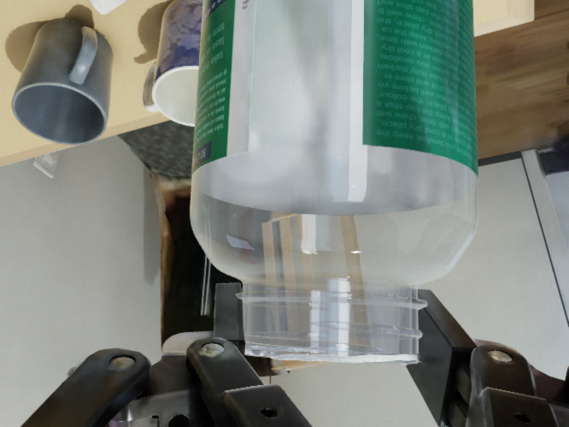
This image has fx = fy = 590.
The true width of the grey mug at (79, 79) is 81 millimetres.
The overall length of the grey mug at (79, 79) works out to 122 millimetres.
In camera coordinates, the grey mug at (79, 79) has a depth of 525 millimetres.
